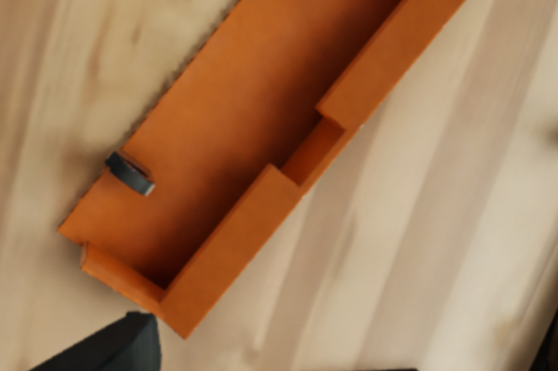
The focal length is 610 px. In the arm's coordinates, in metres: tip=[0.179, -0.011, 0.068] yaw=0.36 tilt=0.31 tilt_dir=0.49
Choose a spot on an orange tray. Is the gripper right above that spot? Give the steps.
Orange tray: pixel (337, 6)
Going straight down, the gripper lands at: (229, 188)
Error right in the image ≈ 0.041 m
Error up in the image ≈ 0.060 m
Image right, in the arm's axes = (cos(yaw), sin(yaw)) = (cos(0.36), sin(0.36)) = (0.936, 0.352)
Image up, in the arm's axes = (-sin(yaw), cos(yaw)) = (-0.352, 0.936)
Move = error right · image right + error up · image up = 0.041 · (0.936, 0.352) + 0.060 · (-0.352, 0.936) = (0.017, 0.071) m
New position = tip + move = (0.179, -0.011) + (0.017, 0.071) = (0.196, 0.060) m
Length of the move = √(0.017² + 0.071²) = 0.073 m
Lined up (within 0.02 m)? 0.073 ≥ 0.02, so no
